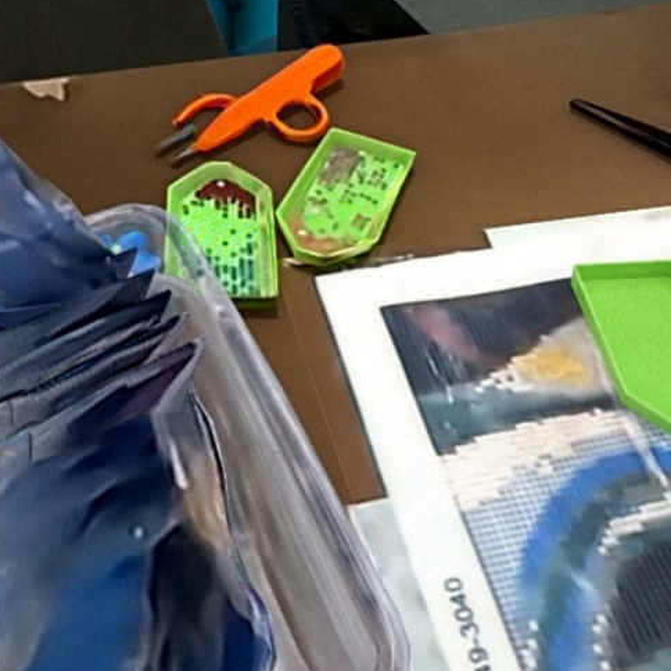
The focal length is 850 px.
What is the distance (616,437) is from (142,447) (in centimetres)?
19.8

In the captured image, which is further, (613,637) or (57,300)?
(613,637)

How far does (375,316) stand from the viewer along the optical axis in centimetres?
37.0

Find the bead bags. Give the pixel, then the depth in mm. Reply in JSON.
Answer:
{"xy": [13, 246], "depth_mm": 221}

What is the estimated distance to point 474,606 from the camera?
0.953 ft

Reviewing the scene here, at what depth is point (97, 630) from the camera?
0.194 m

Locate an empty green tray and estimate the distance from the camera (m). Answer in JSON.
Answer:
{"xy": [653, 348], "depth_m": 0.367}

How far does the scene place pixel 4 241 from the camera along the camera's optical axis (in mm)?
220

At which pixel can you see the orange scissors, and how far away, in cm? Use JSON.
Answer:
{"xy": [293, 81], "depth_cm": 45.1}

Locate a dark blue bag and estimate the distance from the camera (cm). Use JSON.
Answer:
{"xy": [171, 409], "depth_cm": 23.6}

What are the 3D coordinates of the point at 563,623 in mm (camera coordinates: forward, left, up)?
(289, -75, -95)

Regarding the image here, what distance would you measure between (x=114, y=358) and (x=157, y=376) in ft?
0.042

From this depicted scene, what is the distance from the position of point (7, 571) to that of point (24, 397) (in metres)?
0.043

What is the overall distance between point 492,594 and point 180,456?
0.127 m

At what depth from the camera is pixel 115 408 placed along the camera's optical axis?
220 millimetres

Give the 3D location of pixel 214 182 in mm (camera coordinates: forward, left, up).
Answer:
(415, 60, 76)

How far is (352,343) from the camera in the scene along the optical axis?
0.360 metres

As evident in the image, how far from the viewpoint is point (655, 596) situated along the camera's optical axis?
298 millimetres

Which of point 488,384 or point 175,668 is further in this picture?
point 488,384

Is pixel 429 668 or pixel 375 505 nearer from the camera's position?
pixel 429 668

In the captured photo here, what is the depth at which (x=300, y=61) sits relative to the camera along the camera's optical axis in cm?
45.9
